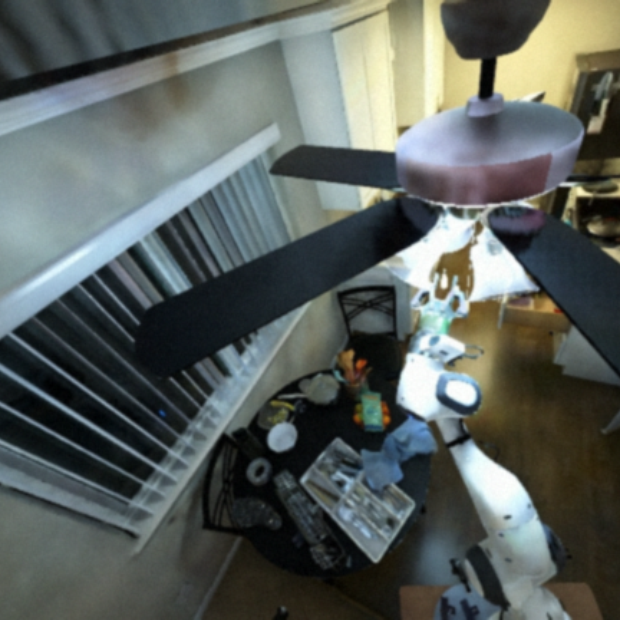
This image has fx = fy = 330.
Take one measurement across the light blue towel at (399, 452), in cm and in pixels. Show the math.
Actual size ≈ 41.0 cm
Edge pixels: (366, 475), (431, 431)
Size in pixels = sqrt((431 - 366)^2 + (475 - 431)^2) = 78 px
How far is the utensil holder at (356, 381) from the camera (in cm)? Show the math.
Actual size ≈ 26.3 cm
Edge pixels: (338, 353), (366, 390)
Size in pixels = sqrt((366 - 338)^2 + (390 - 353)^2) = 46 px
Depth = focal length * actual size / size in pixels = 330 * 26.3 / 46 = 188.7 cm
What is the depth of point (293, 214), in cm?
213.1
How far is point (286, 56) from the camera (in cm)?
178.7
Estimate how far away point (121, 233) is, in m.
1.13
